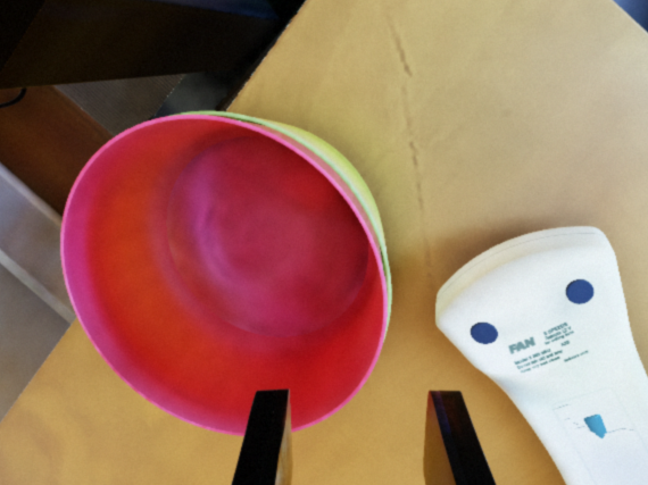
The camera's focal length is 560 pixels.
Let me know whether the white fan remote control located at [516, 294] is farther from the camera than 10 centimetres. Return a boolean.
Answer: True
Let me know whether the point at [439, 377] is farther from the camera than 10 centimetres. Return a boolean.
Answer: True
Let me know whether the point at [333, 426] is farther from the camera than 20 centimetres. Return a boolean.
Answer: True
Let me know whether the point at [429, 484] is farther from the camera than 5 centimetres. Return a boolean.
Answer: True
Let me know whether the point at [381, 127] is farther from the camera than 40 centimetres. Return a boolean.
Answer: False
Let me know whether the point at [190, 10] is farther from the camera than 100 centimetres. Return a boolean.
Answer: False
